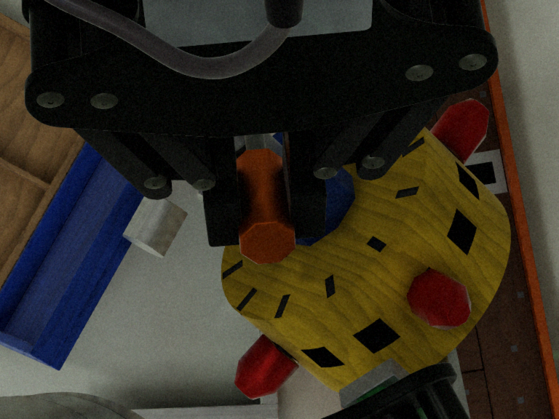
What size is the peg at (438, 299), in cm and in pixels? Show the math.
Physical size ≈ 1.7 cm
Edges: (412, 282), (468, 319)
Apparent size = √((468 − 412)² + (319 − 282)²) = 67 px
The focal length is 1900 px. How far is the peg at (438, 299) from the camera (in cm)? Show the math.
Depth = focal length × physical size / apparent size = 1900 × 1.7 / 67 = 48.2 cm
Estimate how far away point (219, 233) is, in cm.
41.3
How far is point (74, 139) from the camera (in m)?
0.637
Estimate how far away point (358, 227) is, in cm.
47.5
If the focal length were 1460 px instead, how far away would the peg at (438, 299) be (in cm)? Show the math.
Depth = focal length × physical size / apparent size = 1460 × 1.7 / 67 = 37.0 cm
